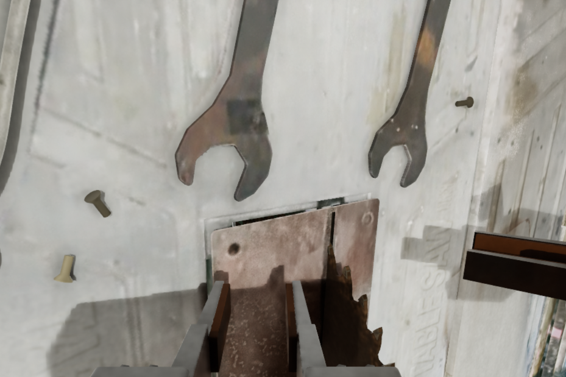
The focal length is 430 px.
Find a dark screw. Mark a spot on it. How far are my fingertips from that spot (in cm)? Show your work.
Where the fingertips would meet: at (258, 297), depth ≈ 19.8 cm
Dark screw: at (103, 208), depth ≈ 19.1 cm
Forward = object depth − fingertip depth = 19.1 − 19.8 = -0.7 cm
Right of the fingertips ≈ -6.9 cm
Down from the fingertips ≈ -4.1 cm
Straight-line distance = √(forward² + right² + down²) = √((-0.7)² + (-6.9)² + (-4.1)²) = 8.1 cm
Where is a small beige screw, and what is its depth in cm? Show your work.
Pixel: (62, 278)
Opposite edges: (63, 281), (64, 255)
Size in the image = √((64 − 63)² + (281 − 255)²) = 26 px
Real size ≈ 1.2 cm
Distance from the camera = focal length × real size ÷ size in the image = 430 × 1.2 ÷ 26 = 19.8 cm
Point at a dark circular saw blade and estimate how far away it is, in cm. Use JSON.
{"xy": [350, 320], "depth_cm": 26.1}
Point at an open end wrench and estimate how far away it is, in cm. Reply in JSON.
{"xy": [242, 120], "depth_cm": 21.8}
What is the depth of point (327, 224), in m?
0.262
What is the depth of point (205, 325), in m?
0.149
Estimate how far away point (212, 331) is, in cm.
15.5
